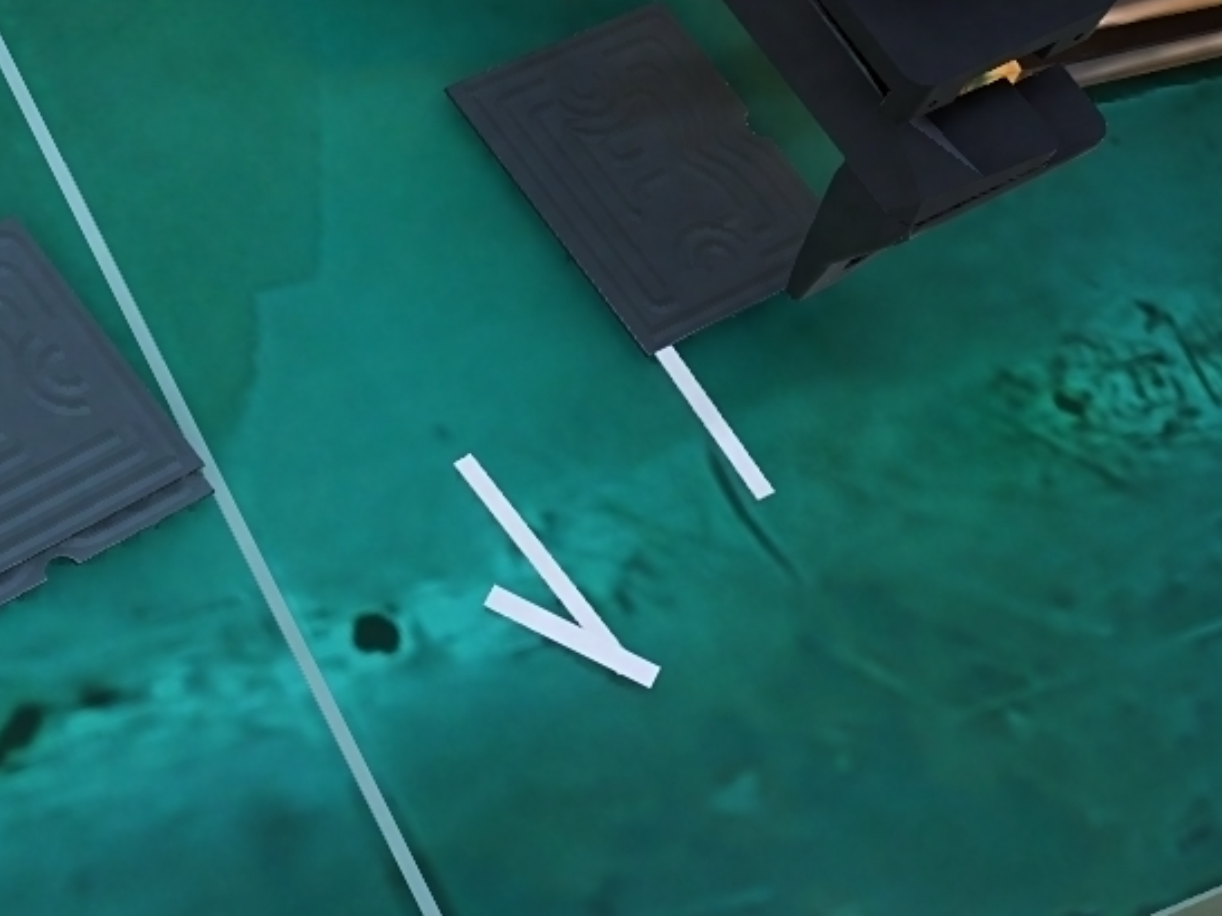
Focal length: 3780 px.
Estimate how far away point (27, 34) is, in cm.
83.7
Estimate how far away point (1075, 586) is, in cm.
85.8
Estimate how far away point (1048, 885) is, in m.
0.808
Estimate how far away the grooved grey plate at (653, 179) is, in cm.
91.6
